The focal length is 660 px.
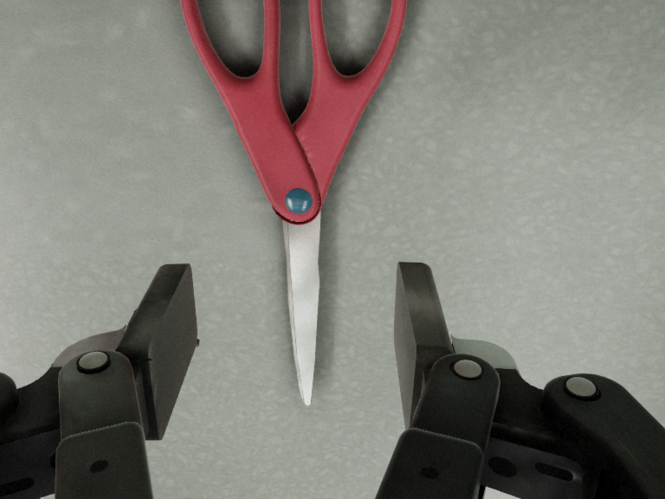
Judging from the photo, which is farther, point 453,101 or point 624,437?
point 453,101

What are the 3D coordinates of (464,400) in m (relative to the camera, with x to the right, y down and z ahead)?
(0.021, 0.024, 0.106)

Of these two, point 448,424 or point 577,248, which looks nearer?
point 448,424

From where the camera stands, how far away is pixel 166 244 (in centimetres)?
24.6

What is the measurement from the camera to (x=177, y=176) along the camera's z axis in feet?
0.767

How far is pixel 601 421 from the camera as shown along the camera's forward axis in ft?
0.332

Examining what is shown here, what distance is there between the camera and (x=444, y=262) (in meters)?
0.249

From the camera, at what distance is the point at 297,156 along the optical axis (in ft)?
0.722

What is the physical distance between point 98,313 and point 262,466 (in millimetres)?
101

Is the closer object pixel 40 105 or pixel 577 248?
pixel 40 105

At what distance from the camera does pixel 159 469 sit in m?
0.296

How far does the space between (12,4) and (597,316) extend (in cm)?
23.7

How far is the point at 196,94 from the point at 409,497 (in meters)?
0.170

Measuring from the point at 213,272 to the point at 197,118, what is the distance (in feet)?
0.197

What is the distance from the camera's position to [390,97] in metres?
0.221

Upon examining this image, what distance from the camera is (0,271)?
0.825 ft

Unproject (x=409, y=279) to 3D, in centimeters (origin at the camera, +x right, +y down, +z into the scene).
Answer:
(1.7, 0.7, 14.5)
